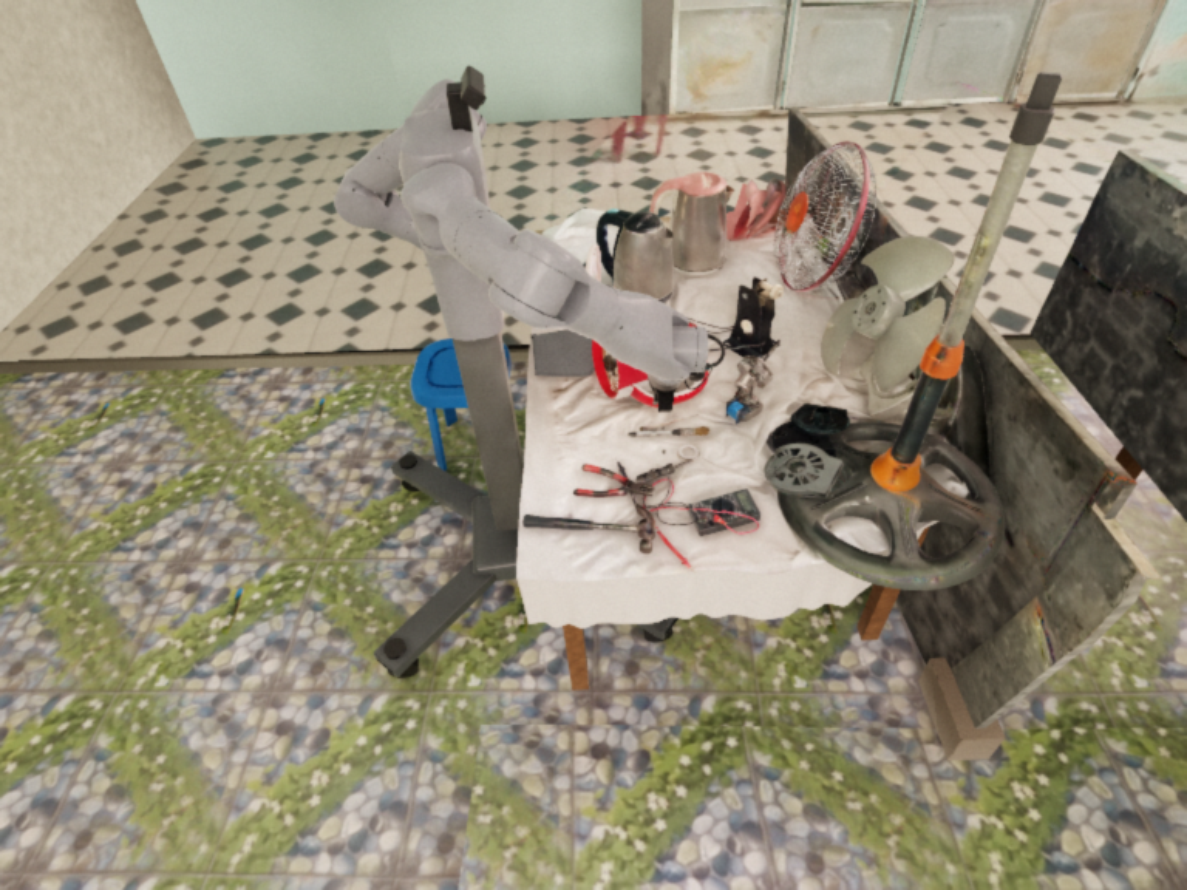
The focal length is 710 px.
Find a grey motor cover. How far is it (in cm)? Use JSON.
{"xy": [782, 465], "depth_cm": 147.3}
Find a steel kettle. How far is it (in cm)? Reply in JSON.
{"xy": [705, 215], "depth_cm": 193.7}
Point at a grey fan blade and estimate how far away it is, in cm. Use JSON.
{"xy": [901, 261], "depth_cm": 161.0}
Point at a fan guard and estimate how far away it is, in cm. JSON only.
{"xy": [795, 221], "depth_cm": 186.9}
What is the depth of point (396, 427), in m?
2.629
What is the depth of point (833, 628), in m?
1.982
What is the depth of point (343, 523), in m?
2.318
